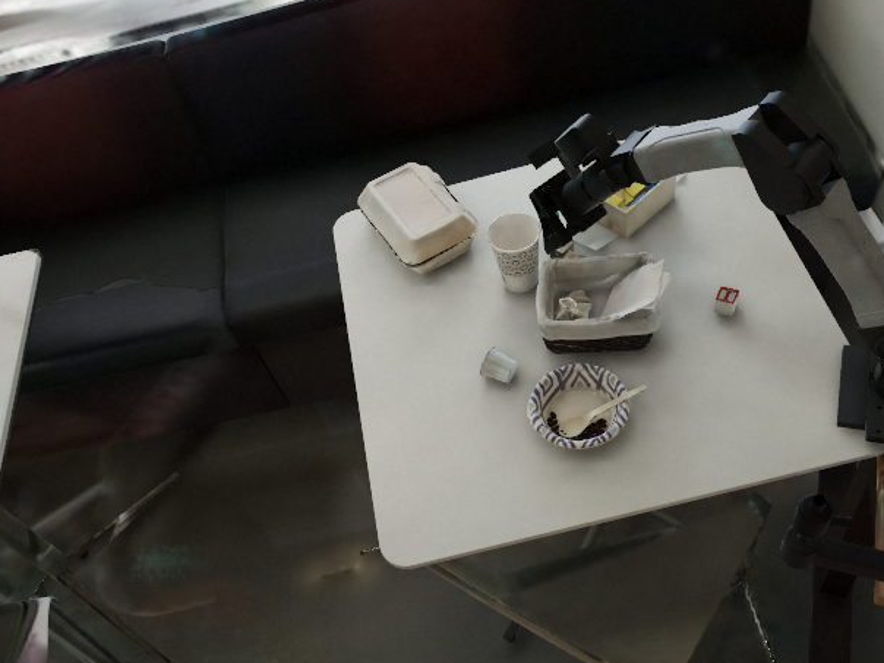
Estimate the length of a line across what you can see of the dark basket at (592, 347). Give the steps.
True span ≈ 16.3 cm
Opposite edges: (545, 347), (649, 341)
Span in the image = √((649 - 545)² + (347 - 341)²) = 104 px
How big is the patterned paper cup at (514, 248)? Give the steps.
True span ≈ 13.1 cm
Opposite edges: (514, 212), (514, 291)
Span in the image = 291 - 212 = 79 px
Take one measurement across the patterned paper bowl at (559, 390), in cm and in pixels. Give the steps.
True span ≈ 15.1 cm
Opposite edges: (532, 390), (626, 421)
Span in the image = √((626 - 532)² + (421 - 390)²) = 99 px
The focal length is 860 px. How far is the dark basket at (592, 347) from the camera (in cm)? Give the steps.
Depth = focal length · true span / span in the image = 860 · 16.3 / 104 = 134.8 cm
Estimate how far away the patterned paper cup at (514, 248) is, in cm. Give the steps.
Depth = focal length · true span / span in the image = 860 · 13.1 / 79 = 142.6 cm
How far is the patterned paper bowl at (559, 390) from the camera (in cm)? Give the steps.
Depth = focal length · true span / span in the image = 860 · 15.1 / 99 = 131.2 cm
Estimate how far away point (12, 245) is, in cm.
219.5
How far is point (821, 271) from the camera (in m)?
2.177
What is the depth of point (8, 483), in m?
2.406
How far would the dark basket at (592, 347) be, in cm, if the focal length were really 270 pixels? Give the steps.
Depth = focal length · true span / span in the image = 270 · 16.3 / 104 = 42.3 cm
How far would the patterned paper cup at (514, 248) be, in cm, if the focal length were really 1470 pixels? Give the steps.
Depth = focal length · true span / span in the image = 1470 · 13.1 / 79 = 243.8 cm
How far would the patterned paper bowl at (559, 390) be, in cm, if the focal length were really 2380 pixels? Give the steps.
Depth = focal length · true span / span in the image = 2380 · 15.1 / 99 = 363.0 cm
